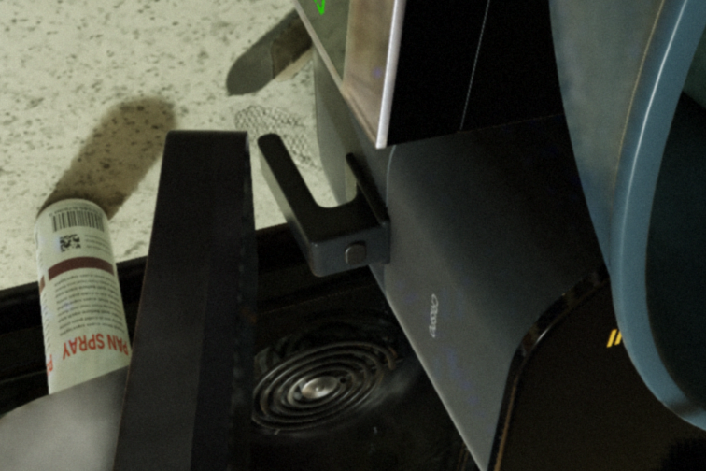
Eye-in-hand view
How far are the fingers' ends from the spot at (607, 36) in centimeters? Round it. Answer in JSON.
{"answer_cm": 3}

